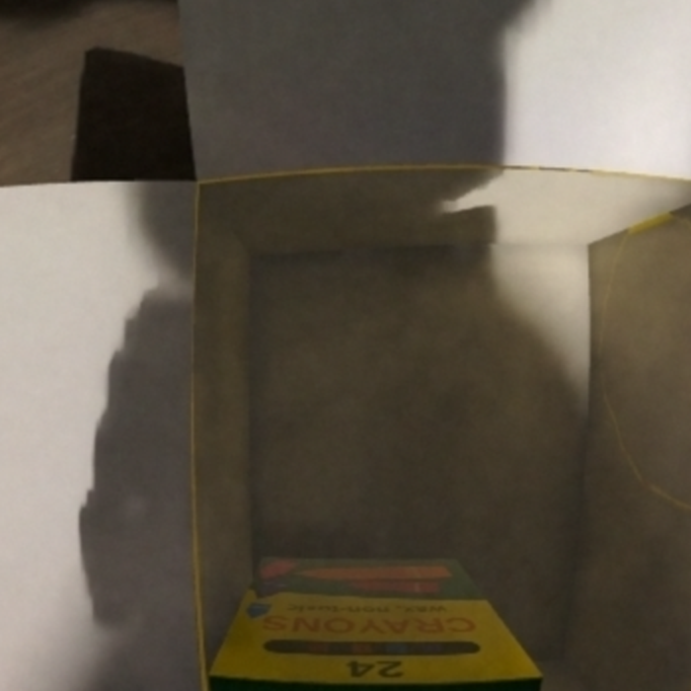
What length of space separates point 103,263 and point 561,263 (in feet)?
0.59

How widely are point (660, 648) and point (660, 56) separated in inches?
6.84

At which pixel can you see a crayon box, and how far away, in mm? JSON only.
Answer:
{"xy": [374, 680], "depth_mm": 97}

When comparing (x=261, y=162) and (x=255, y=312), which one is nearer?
(x=261, y=162)

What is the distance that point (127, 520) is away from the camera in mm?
112

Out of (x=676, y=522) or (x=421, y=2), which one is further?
(x=676, y=522)

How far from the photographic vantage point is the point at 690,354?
0.486 feet

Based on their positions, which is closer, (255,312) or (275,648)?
(275,648)

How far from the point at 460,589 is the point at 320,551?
0.08 meters

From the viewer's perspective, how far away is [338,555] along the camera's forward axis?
8.55 inches

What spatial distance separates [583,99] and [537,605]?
200 millimetres

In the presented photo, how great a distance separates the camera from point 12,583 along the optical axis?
0.09 meters

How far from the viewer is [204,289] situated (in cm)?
13.3

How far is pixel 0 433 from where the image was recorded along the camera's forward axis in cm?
9.5

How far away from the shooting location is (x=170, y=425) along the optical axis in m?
0.12

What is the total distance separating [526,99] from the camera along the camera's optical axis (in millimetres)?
117

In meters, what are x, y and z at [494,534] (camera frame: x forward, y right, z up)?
(0.218, 0.062, -0.077)

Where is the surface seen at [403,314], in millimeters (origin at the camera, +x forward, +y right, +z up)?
(220, 23, 12)
